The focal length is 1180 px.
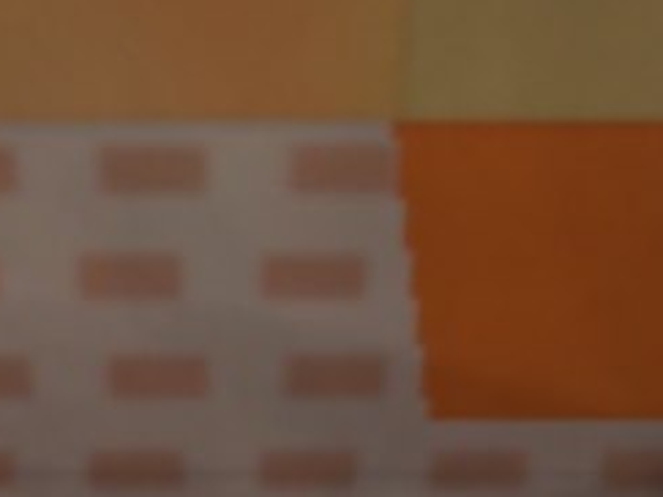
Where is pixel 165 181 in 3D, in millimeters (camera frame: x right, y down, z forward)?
(-12, -5, 86)

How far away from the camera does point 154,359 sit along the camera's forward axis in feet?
0.30

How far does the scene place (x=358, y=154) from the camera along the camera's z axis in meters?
0.09

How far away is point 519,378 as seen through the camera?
97 millimetres

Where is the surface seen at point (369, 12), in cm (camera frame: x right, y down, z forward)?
(0.3, -1.6, 8.1)

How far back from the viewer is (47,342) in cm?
9.2

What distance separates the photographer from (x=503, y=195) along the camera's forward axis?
0.292ft

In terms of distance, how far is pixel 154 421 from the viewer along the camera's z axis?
0.10 metres

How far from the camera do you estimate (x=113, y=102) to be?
0.08 meters

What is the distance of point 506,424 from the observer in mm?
99

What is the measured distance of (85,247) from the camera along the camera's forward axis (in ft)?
0.29
